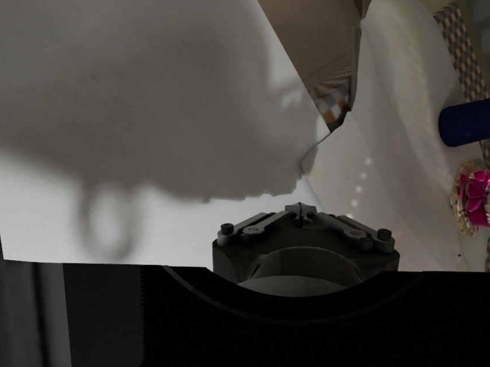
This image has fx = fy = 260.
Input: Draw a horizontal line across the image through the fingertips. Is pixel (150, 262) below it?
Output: yes
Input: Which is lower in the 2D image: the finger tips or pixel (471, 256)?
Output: pixel (471, 256)
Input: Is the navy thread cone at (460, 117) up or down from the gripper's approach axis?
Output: up
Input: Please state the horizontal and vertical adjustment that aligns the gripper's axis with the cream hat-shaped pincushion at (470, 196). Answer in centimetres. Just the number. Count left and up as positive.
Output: [-24.5, -2.4]
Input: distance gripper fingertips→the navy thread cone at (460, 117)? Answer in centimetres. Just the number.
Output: 27.3
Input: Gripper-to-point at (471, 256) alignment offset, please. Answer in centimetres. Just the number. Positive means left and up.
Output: [-29.9, -14.2]
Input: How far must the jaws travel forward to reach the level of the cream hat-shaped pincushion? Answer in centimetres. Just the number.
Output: 13.4
